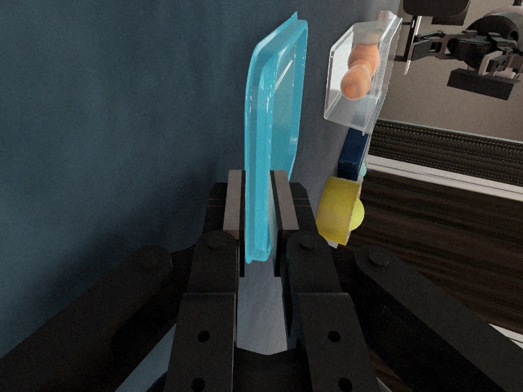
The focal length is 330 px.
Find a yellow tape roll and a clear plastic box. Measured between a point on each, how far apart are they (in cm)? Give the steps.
Yellow tape roll: at (337, 216), depth: about 49.0 cm
Clear plastic box: at (373, 60), depth: about 31.5 cm
Gap across the image: about 17.6 cm
Depth gap = 49.0 - 31.5 = 17.5 cm
Straight-line distance = sqrt(gap across the image^2 + depth gap^2) = sqrt(17.6^2 + 17.5^2) = 24.8 cm
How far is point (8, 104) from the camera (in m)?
0.076
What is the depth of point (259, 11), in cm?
17.9
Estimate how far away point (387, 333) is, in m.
0.092
